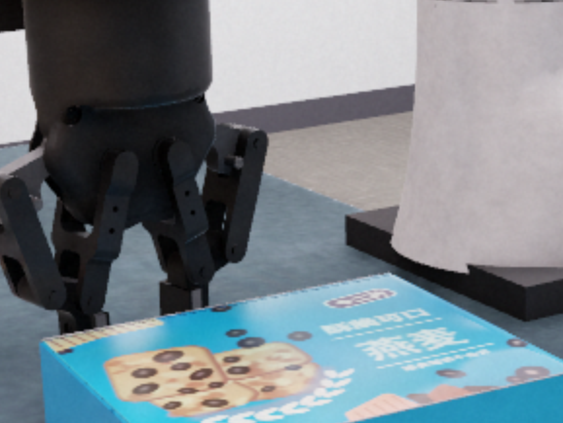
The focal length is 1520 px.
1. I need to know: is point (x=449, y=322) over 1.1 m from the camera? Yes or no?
No
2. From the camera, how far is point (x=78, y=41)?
0.587 m
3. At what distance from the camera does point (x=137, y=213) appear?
0.630 m
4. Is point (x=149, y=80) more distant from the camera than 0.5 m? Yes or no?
Yes
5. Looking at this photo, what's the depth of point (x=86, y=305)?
0.620 m
